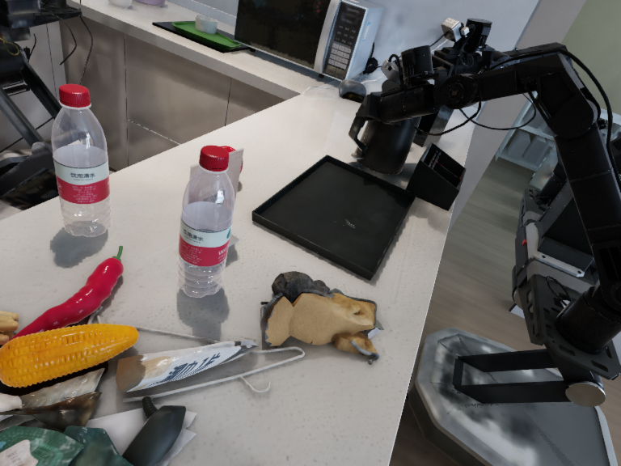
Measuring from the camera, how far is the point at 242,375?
438mm

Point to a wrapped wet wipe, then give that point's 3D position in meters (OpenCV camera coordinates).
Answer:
(189, 358), at (-0.130, 0.135, 0.411)

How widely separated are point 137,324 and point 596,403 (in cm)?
122.0

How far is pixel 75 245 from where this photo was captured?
0.53 meters

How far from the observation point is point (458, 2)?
152.5cm

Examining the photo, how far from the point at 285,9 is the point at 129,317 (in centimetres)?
136.5

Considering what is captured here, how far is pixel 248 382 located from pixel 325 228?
0.34m

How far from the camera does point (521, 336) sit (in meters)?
1.93

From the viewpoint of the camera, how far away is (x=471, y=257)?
94.40 inches

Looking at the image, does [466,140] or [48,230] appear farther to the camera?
[466,140]

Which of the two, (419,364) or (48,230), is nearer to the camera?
(48,230)

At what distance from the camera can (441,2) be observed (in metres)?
1.55

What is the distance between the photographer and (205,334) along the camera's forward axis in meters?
0.47

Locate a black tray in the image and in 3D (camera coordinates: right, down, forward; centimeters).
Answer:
(332, 222), at (4.3, -2.1, 73.8)

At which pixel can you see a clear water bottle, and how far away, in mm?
[73,171], 481 mm

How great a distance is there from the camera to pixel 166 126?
1.68 m

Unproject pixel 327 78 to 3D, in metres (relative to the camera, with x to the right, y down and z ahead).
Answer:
(0.073, -0.652, 1.606)

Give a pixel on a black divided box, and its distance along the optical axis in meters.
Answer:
(431, 179), 0.892 meters

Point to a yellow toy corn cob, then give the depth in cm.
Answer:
(107,343), 39.3 cm

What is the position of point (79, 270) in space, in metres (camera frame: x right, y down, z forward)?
(-0.303, 0.049, 0.501)

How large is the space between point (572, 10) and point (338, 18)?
0.86 m

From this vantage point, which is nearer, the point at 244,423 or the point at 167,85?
the point at 244,423
